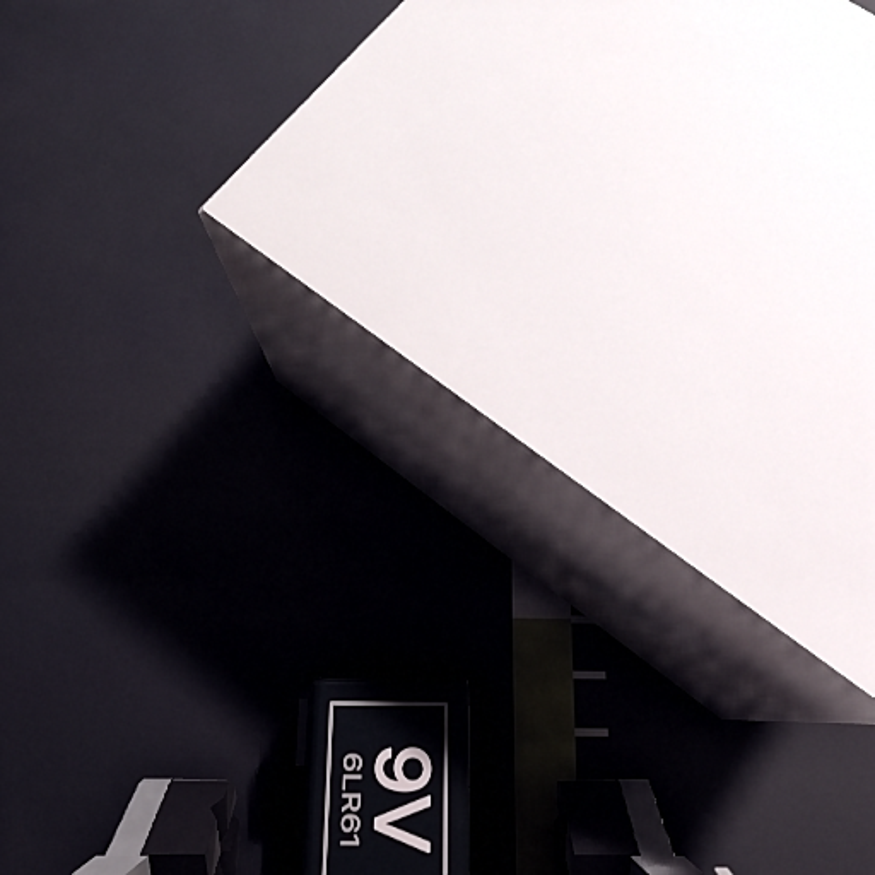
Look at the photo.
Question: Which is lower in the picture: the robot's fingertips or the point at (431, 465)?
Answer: The robot's fingertips.

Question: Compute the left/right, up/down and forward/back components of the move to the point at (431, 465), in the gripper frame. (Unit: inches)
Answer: 0.2 in right, then 2.1 in up, then 0.8 in forward.

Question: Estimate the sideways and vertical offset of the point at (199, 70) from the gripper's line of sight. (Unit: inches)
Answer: 1.9 in left, then 4.7 in up.

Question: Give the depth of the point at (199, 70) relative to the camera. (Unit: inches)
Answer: 7.6 in.

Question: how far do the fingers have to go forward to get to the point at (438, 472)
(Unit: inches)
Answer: 0.8 in.

